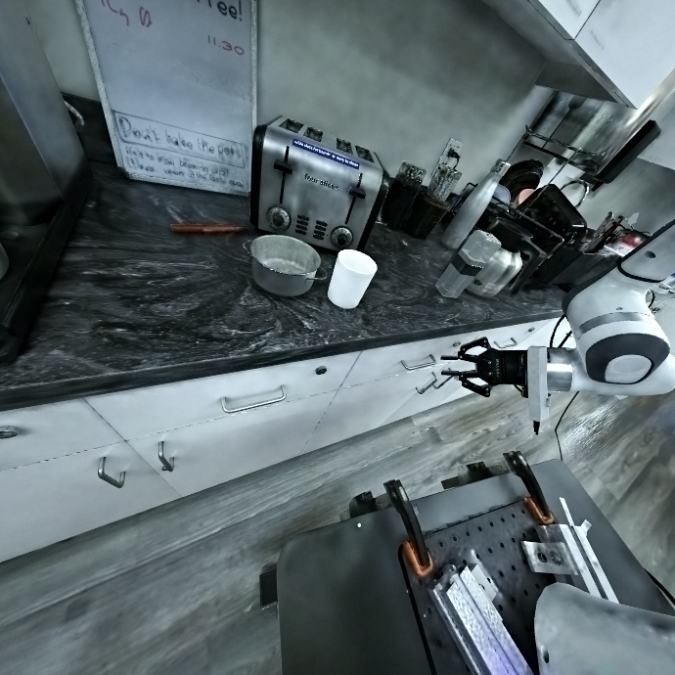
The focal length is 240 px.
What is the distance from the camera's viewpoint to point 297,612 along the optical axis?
0.28 m

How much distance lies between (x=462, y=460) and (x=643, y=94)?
1.45 metres

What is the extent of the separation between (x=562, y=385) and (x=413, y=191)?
61.9 centimetres

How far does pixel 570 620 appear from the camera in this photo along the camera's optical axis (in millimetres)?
253

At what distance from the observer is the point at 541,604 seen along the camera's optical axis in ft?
0.91

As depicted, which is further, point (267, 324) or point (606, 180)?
point (606, 180)

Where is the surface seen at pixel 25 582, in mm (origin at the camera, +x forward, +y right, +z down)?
(675, -846, 663)

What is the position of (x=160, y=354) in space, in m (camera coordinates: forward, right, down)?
(0.291, -0.213, 0.019)

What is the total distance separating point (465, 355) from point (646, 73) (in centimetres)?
78.2

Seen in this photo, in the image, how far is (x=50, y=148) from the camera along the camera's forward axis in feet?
1.09

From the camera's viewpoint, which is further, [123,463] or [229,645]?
[229,645]

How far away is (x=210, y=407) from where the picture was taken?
41.7 centimetres

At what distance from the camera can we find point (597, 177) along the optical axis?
1.10 metres

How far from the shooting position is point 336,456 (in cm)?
111.7

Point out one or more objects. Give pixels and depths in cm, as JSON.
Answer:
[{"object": "white mug", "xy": [353, 273], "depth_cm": 38.7}, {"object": "cupboard door", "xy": [356, 399], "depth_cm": 69.3}, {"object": "cabinet door", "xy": [230, 448], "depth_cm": 61.2}]

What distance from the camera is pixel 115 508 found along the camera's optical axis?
2.082ft

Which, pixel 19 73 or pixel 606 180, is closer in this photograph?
pixel 19 73

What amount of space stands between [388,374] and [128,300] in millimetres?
538
